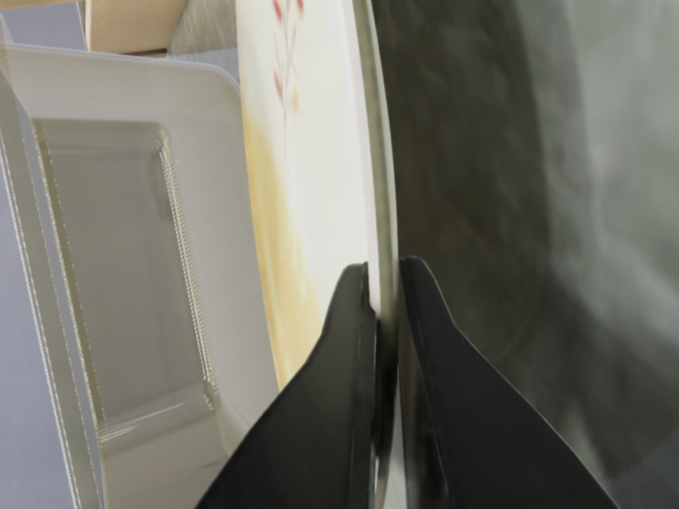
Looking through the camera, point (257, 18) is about 29.2 centimetres away.
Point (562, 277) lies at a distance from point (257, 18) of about 17.8 centimetres.
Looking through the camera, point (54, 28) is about 74.3 centimetres away.
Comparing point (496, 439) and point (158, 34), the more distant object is point (158, 34).
